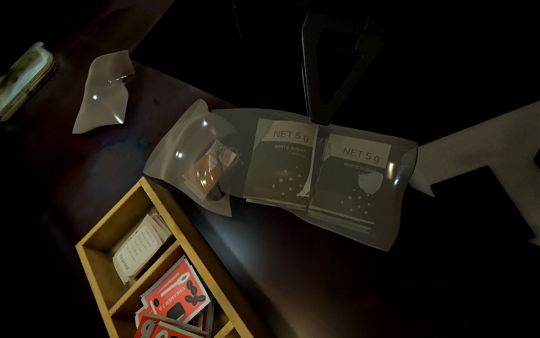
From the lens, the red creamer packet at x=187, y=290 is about 12.6 inches away.
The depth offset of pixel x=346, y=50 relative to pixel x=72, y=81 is -18.0 inches.
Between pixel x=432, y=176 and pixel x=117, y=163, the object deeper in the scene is pixel x=432, y=176.
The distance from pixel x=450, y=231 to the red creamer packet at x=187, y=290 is 10.0 inches.
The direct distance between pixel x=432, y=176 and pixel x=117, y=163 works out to 30.8 inches.
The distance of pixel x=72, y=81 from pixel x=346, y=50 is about 26.8 inches.
